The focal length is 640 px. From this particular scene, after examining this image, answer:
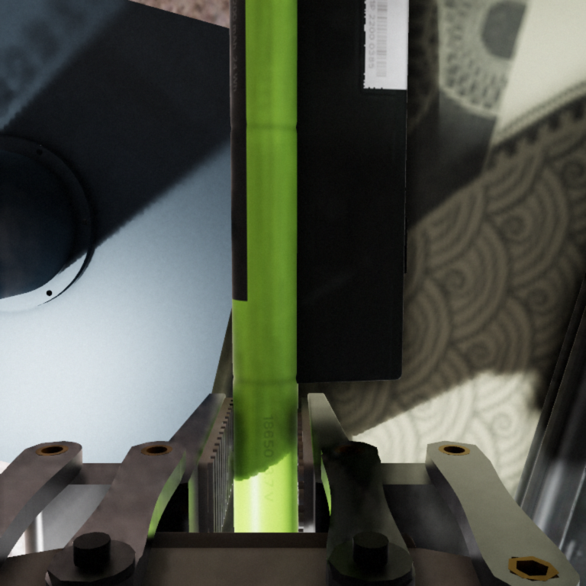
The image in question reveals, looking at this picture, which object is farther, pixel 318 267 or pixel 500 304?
pixel 500 304

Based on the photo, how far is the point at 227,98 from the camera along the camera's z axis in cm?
68.8

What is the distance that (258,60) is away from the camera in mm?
162

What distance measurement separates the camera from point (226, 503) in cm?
15.9

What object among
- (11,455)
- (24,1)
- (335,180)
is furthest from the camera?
(11,455)

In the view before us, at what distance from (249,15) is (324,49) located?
21 millimetres

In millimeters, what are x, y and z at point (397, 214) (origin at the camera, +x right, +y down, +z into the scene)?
(29, -22, 176)

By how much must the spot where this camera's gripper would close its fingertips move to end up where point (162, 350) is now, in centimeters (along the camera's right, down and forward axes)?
(-13.8, 2.3, 53.3)

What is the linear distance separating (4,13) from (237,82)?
2.107 ft

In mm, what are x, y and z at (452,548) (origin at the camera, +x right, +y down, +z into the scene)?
(30, 48, 120)

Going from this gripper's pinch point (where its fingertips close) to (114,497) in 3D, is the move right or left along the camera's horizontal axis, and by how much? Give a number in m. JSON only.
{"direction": "left", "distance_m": 0.021}

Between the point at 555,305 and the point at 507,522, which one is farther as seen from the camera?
the point at 555,305

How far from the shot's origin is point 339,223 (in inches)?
6.85

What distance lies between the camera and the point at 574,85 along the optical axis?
190mm

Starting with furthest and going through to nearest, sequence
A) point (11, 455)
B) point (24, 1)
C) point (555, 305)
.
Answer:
1. point (11, 455)
2. point (24, 1)
3. point (555, 305)

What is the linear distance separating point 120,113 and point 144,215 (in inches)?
4.40

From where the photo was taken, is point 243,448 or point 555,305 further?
point 555,305

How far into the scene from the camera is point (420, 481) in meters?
0.12

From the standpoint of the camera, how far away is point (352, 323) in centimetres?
17.7

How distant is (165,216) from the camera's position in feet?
2.30

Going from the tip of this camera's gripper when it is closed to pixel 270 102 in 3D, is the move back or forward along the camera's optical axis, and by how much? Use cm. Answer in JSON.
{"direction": "back", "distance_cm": 2.1}

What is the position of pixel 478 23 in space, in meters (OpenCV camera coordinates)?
(0.054, -0.078, 0.187)

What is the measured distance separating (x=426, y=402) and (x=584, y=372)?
0.05m

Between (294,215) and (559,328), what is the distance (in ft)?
0.30

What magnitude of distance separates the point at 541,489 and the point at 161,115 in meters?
0.60

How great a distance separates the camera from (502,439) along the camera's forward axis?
0.20 m

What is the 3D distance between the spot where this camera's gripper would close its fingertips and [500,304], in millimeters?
82
